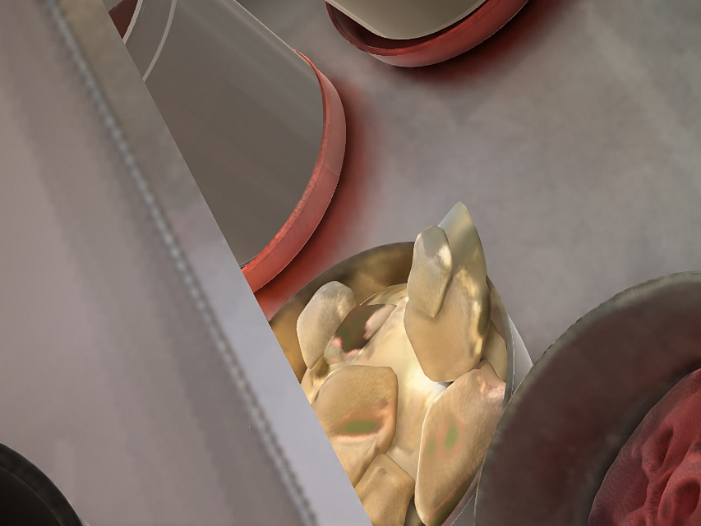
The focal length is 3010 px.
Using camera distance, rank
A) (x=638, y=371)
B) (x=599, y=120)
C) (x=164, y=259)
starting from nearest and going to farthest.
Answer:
(x=164, y=259) < (x=638, y=371) < (x=599, y=120)

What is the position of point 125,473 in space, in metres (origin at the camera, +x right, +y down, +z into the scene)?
(-0.056, 0.052, 0.746)

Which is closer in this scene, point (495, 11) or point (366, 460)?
point (366, 460)

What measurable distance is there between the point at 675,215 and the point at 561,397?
0.12 metres

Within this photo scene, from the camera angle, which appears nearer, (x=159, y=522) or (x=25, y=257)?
(x=159, y=522)

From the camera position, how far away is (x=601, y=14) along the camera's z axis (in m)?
1.41

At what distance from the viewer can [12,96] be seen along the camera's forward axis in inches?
33.36

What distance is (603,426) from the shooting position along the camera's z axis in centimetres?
125.1

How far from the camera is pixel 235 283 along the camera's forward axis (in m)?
0.79

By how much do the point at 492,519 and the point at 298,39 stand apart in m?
0.41

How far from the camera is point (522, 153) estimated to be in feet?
4.61

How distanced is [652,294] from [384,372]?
13.0 centimetres

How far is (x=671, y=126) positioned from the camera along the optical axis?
4.430ft

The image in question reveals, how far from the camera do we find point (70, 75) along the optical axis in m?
0.83

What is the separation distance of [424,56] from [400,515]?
29.3 cm

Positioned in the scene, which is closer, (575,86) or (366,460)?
(366,460)

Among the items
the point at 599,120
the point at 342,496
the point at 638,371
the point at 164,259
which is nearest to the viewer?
the point at 342,496

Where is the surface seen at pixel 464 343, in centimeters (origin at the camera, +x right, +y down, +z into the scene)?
(4.8, 3.4, 126.4)

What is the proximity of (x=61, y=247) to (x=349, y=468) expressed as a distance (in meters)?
0.48

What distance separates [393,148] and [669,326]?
27.5 cm

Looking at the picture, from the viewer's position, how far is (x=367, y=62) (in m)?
1.51

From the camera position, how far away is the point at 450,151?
1439 mm

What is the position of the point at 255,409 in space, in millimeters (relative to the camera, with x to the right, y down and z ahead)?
(-23, 35, 727)
